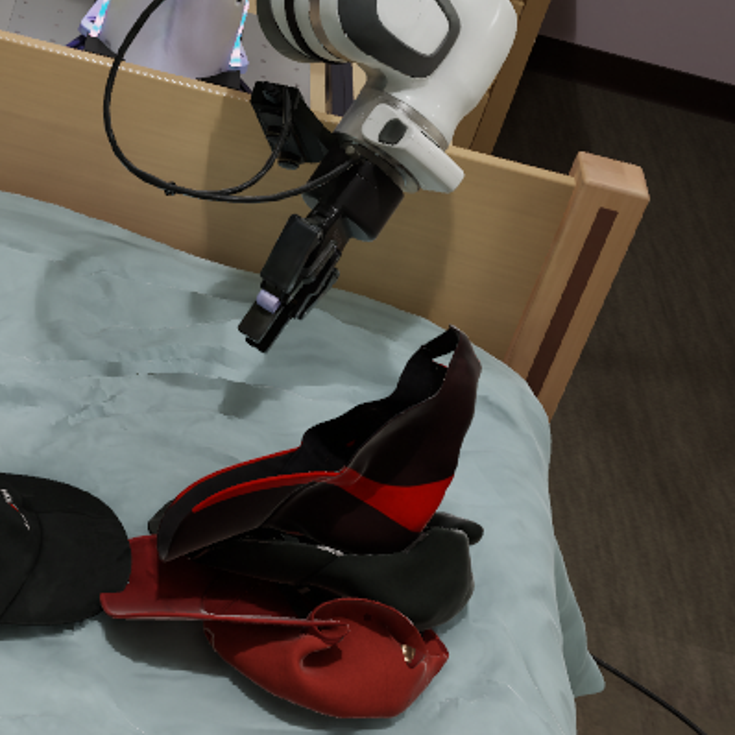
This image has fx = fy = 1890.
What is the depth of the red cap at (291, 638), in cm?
140.7
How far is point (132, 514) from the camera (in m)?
1.498
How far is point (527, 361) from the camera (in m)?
1.869
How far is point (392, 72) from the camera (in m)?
1.545
